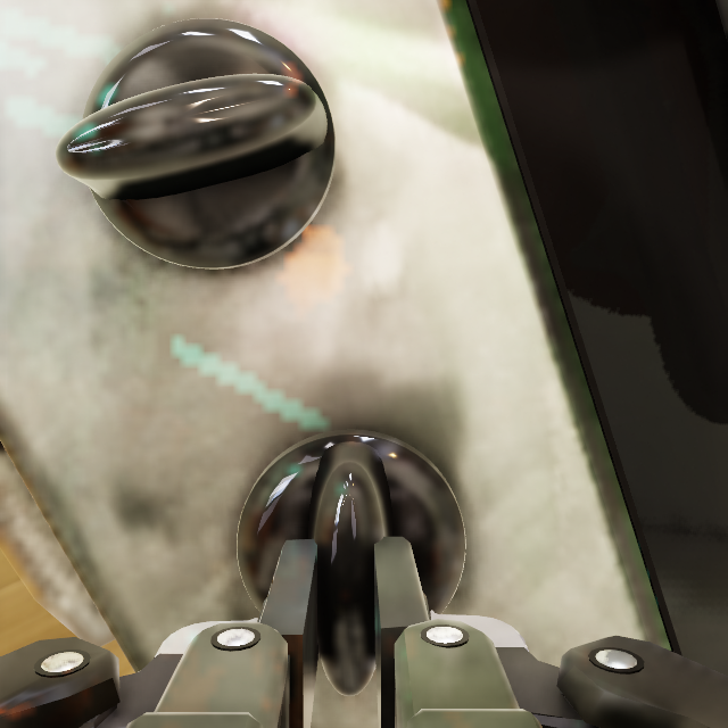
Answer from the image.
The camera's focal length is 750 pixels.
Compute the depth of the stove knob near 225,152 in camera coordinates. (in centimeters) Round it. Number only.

12

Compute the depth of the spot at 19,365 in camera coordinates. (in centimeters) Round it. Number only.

15

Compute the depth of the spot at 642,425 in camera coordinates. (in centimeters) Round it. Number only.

17

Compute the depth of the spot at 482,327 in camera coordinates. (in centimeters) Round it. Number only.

15

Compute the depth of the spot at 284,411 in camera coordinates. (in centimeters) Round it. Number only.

15

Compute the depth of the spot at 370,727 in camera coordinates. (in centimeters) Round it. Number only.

16

